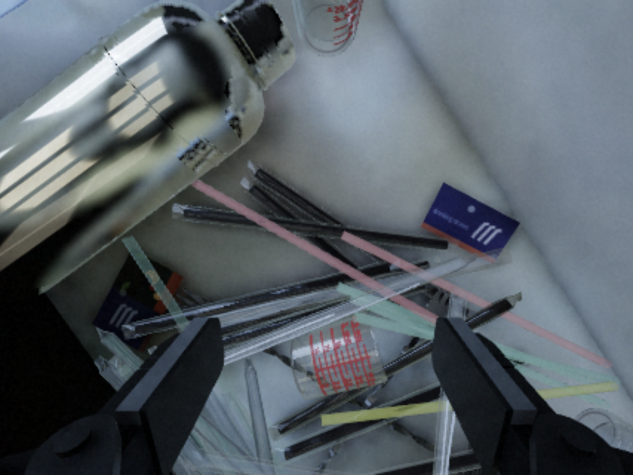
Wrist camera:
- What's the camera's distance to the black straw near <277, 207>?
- 183 millimeters
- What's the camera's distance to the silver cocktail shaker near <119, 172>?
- 131 millimeters
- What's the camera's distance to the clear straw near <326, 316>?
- 161 millimeters
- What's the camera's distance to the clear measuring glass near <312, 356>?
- 153 millimeters
